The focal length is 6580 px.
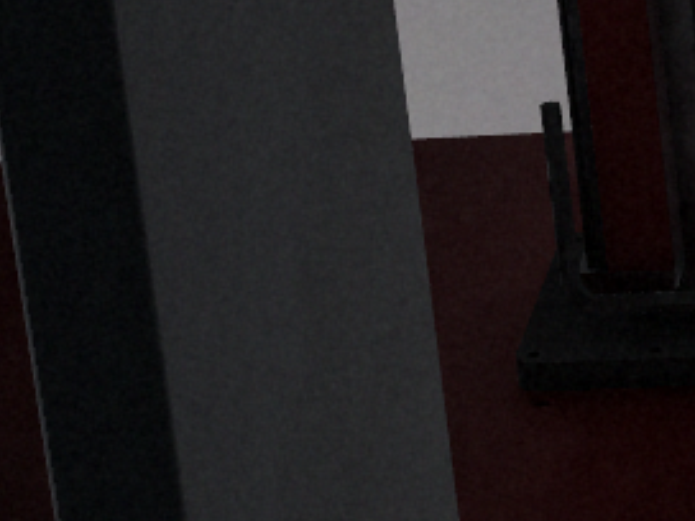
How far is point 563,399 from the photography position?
10.493ft

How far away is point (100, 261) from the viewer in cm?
212.6

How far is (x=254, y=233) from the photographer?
2287 millimetres

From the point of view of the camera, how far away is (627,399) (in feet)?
10.462

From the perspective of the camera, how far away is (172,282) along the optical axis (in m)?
2.165

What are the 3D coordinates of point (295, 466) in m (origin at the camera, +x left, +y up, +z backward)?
(0.019, -0.073, -2.334)

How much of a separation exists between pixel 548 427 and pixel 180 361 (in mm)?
1011

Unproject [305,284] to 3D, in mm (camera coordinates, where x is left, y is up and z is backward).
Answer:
(15, -9, -2364)

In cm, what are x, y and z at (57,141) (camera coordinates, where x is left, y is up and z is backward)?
(9.3, 3.8, -211.2)

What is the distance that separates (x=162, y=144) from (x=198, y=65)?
6.3 cm

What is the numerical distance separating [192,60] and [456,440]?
38.45 inches

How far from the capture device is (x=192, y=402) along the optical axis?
2.185m

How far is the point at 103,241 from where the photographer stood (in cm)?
212.3

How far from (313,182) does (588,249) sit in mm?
823

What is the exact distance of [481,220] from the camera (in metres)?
3.432

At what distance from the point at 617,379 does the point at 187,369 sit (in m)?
1.038

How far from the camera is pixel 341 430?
241.2 centimetres
